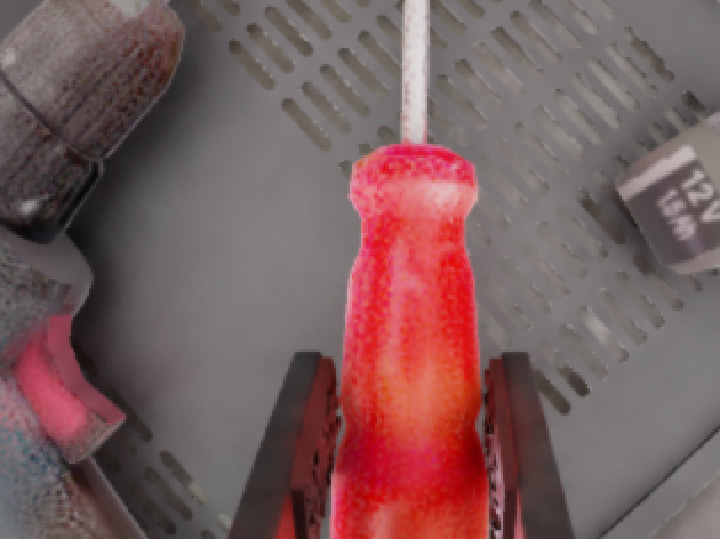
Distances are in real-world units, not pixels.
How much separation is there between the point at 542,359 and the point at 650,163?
0.220ft

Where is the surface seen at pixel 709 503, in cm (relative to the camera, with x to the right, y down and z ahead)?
(9.8, 6.6, 21.0)

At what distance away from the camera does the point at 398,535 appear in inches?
5.28

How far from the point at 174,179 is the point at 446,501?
0.130 meters

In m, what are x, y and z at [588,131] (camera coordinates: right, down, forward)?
(0.062, -0.038, 0.217)

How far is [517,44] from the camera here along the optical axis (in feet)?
0.716

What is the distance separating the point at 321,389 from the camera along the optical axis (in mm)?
142

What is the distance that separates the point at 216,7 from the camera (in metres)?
0.227

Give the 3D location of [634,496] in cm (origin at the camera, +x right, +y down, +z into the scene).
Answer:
(7.5, 6.3, 21.1)

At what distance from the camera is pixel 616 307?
215 millimetres

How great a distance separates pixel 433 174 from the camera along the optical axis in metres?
0.141

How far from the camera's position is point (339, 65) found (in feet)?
0.731

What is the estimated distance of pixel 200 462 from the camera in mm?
224

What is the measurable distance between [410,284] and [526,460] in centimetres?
3.7

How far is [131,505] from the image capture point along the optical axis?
0.225 metres
